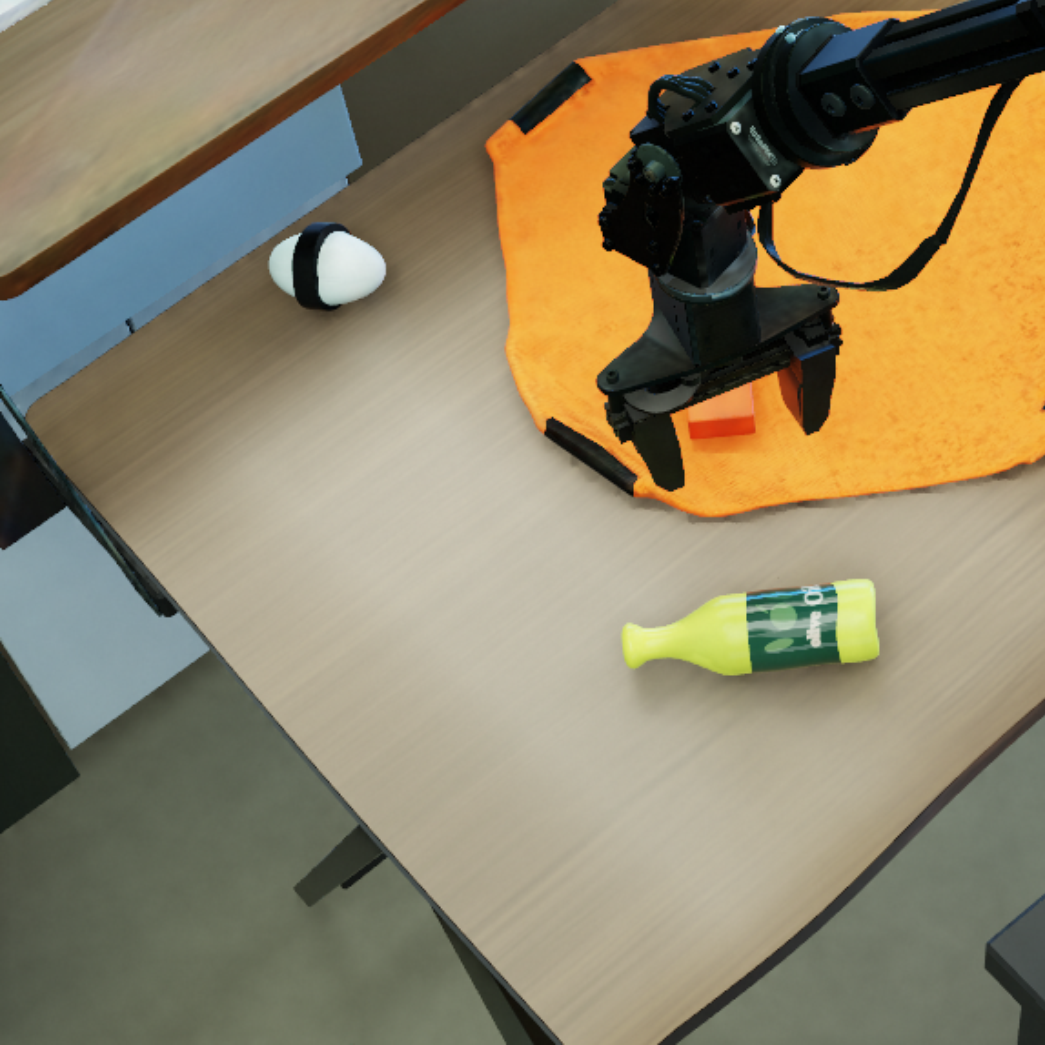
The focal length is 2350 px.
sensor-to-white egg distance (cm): 106.6
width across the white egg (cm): 4.4
